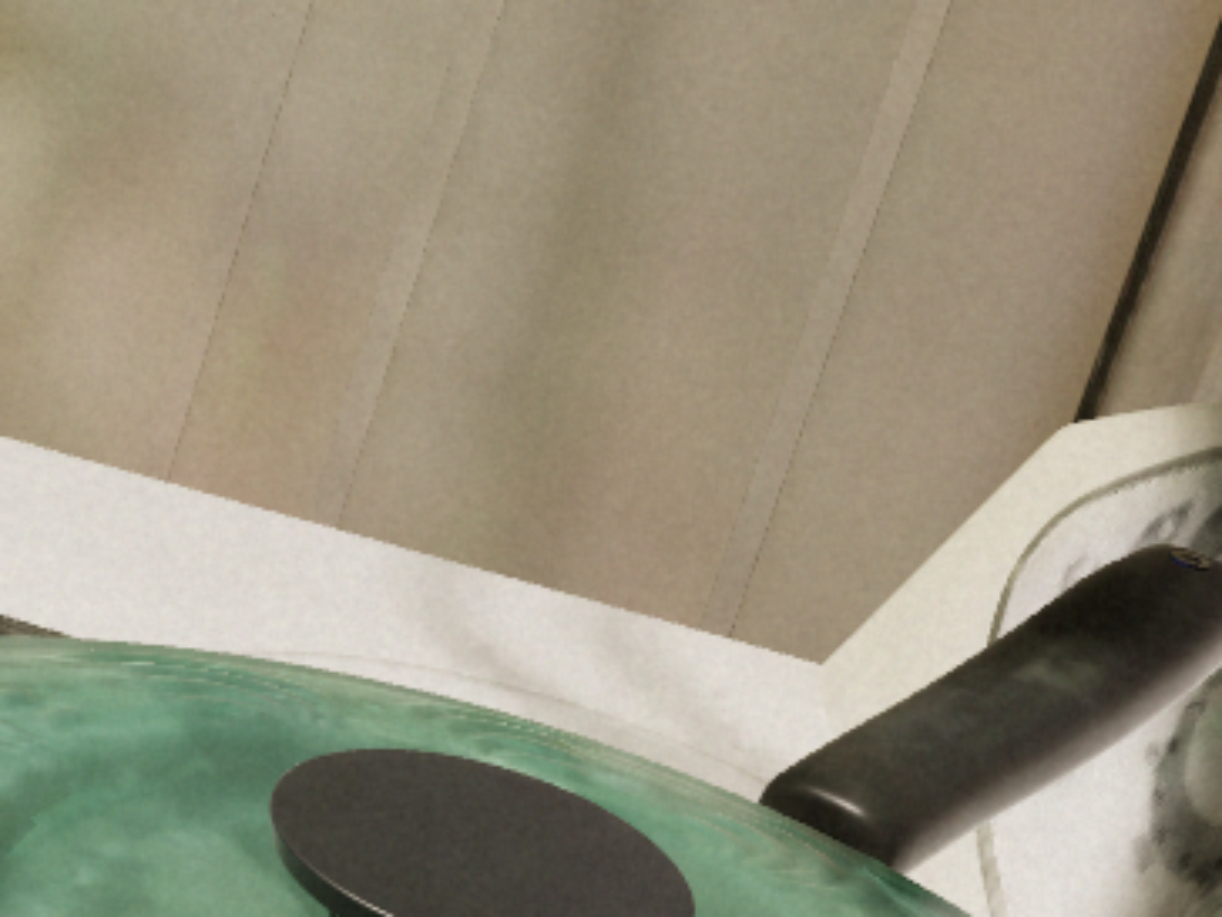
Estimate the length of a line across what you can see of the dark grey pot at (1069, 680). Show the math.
Actual span: about 2.5 cm
Edge pixels: (977, 651), (1059, 778)
Apparent span = sqrt((1059 - 977)^2 + (778 - 651)^2) = 151 px
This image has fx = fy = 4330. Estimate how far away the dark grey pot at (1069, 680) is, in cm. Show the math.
Distance = focal length * actual span / apparent span = 4330 * 2.5 / 151 = 71.7 cm
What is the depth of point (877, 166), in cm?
215.9
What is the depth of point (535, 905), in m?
0.52
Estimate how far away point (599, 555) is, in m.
2.23
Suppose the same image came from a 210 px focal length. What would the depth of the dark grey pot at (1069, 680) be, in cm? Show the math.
Distance = focal length * actual span / apparent span = 210 * 2.5 / 151 = 3.5 cm
